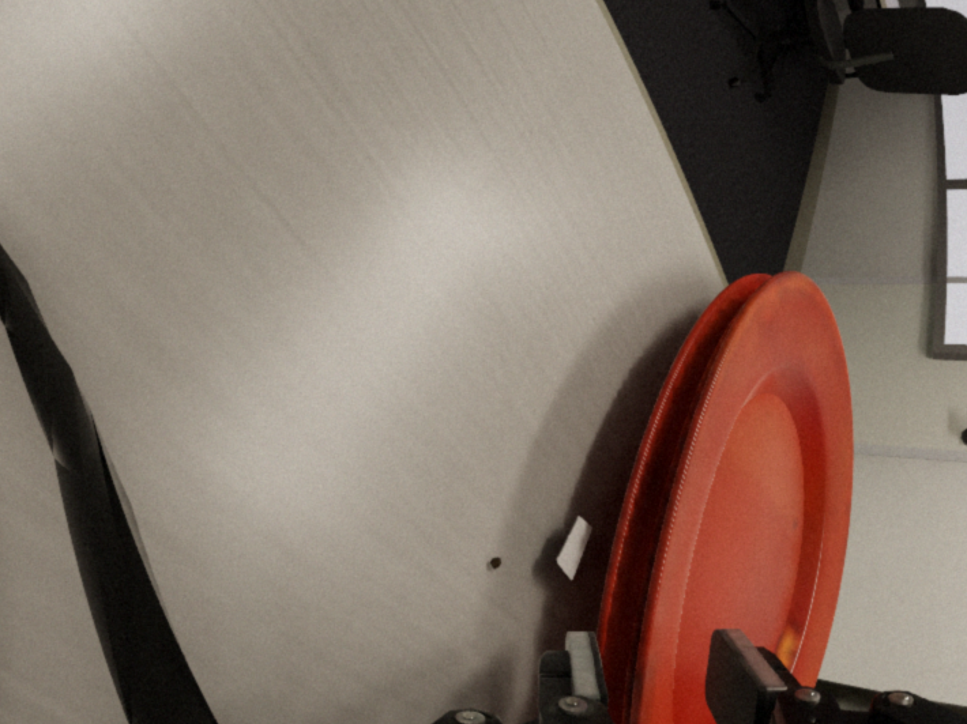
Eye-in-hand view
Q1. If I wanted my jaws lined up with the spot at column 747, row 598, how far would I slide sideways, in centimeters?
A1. right 6.3 cm

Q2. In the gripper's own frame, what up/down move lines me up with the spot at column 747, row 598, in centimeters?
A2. down 2.5 cm

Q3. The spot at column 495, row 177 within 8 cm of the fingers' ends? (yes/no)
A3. no

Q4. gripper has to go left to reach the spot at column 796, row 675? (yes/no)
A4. no

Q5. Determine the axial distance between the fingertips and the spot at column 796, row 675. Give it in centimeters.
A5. ~15.6 cm

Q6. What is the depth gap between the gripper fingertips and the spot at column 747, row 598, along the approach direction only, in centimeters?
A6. ~10.9 cm

